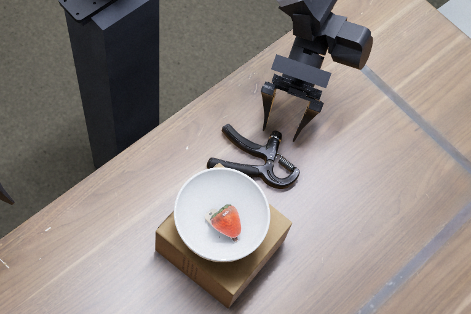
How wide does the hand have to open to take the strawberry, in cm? 4.7 cm
